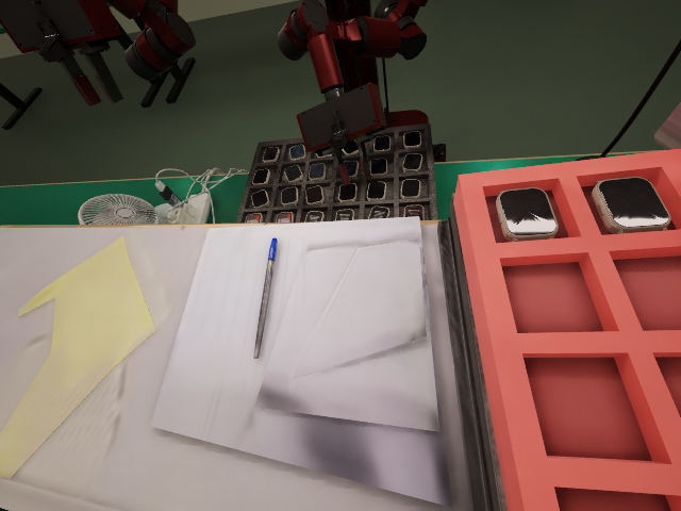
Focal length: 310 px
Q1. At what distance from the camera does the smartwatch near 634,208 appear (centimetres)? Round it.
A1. 23 centimetres

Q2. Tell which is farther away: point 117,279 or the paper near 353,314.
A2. point 117,279

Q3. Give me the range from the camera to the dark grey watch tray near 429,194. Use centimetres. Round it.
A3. 62 centimetres

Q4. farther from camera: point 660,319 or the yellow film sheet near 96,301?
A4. the yellow film sheet near 96,301

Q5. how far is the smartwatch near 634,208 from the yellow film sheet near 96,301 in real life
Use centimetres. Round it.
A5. 60 centimetres

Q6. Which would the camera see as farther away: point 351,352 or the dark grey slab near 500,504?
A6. point 351,352

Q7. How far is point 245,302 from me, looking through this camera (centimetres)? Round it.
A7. 37 centimetres

